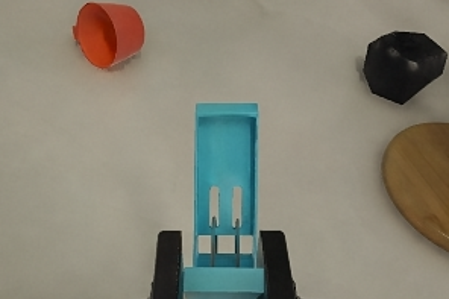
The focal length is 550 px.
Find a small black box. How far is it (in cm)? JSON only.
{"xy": [422, 64], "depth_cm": 53.6}
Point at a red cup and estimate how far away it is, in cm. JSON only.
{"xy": [99, 25], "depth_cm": 53.7}
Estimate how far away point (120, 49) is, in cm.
50.1
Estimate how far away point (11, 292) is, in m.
0.37
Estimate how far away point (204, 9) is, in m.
0.62
